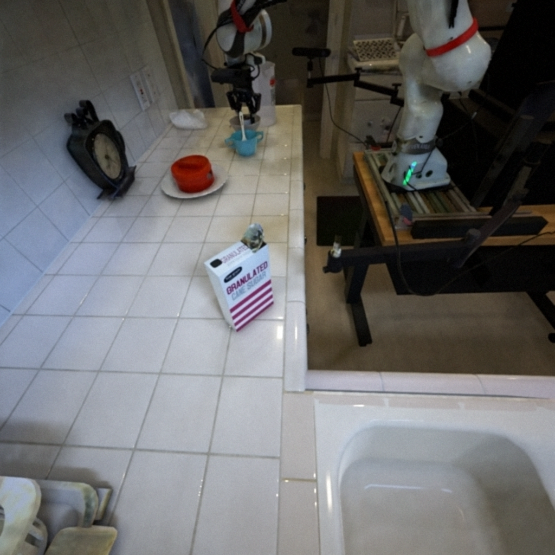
Straight-line distance, the granulated sugar box at (246, 260) to the chequered board at (376, 46): 2325 mm.
The black cup shaped clock at (107, 143) sits 770 mm from the camera.
Seen from the camera, the chequered board at (376, 46) lies at a depth of 1877 mm.
The depth of the spot at (462, 118) is 907 mm.
